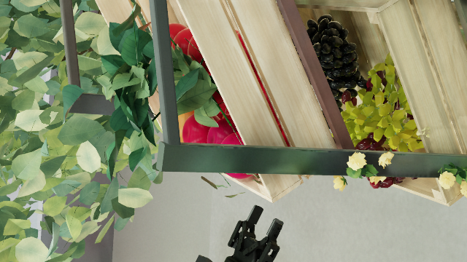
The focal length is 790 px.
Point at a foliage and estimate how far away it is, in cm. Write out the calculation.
Pixel: (136, 41)
Edges: (118, 23), (133, 171)
Span in the image = √((133 − 118)² + (171 − 23)²) = 149 px
True span ≈ 25.0 cm
Depth = focal length × true span ÷ span in the image = 790 × 25.0 ÷ 149 = 132.6 cm
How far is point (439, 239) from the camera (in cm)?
265.5
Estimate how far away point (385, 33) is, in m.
1.257
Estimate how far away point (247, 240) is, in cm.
160.7
